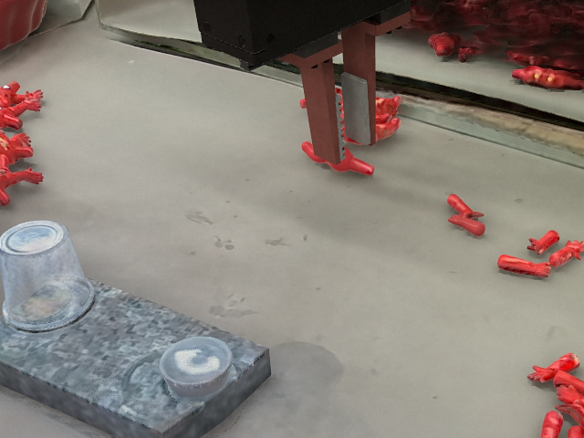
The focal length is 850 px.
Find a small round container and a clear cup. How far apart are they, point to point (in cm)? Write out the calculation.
Small round container: pixel (211, 366), depth ≈ 32.0 cm
Clear cup: pixel (62, 293), depth ≈ 35.0 cm
Gap in the image plane ≈ 7.1 cm
Depth gap = 35.0 − 32.0 = 3.0 cm
Distance = √(gap in the image plane² + depth gap²) = √(7.1² + 3.0²) = 7.7 cm
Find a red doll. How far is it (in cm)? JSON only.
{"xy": [5, 121], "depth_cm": 54.9}
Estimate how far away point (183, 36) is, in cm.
65.3
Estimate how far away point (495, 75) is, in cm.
58.4
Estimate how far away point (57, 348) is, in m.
0.344
